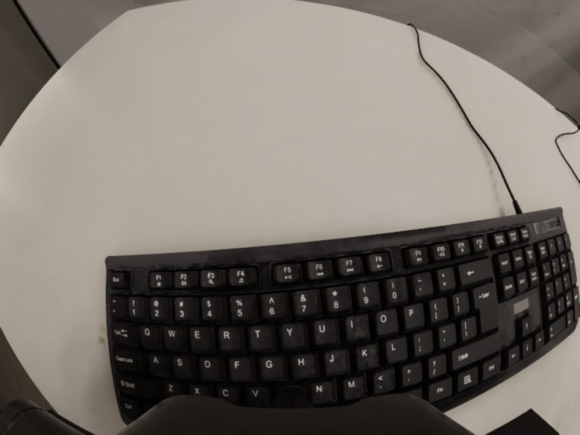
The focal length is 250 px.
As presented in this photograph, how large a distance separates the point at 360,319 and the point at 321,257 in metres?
0.046

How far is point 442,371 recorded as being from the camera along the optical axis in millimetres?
122

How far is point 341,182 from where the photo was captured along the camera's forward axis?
0.199m

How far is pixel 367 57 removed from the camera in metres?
0.265

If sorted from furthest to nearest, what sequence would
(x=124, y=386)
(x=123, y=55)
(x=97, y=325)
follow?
(x=123, y=55) → (x=97, y=325) → (x=124, y=386)

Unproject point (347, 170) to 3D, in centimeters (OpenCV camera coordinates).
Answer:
(4.7, -3.9, 20.3)

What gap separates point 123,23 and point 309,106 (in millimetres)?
588

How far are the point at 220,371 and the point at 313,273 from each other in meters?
0.084

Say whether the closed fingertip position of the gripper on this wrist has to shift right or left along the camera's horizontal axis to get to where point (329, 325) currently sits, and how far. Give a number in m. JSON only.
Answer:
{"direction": "right", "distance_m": 0.023}

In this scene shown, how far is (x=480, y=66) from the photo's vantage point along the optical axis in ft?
0.905

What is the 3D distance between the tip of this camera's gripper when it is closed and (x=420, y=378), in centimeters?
8.2

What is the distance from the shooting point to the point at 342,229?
0.606ft

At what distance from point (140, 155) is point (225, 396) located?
8.97 inches

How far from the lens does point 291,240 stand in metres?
0.183

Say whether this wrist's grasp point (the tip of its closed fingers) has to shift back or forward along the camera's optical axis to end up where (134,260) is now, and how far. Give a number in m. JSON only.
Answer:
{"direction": "forward", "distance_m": 0.039}

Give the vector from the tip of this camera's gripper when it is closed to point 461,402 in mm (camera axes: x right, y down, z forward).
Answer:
(126, 39, 3)

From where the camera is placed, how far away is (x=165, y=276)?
0.149 metres

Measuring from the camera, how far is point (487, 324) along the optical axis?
0.129 metres

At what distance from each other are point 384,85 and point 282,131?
0.444 ft

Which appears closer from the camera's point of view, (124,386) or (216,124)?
(124,386)

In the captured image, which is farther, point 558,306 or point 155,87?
point 155,87

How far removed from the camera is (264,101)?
0.236 m

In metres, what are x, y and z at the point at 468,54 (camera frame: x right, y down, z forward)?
(0.303, -0.276, 0.287)

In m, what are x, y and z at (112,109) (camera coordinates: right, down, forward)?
(-0.235, -0.142, 0.253)

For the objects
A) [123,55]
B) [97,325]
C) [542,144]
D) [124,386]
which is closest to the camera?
[124,386]

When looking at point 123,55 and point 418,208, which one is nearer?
point 418,208

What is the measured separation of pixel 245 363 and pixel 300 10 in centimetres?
47.9
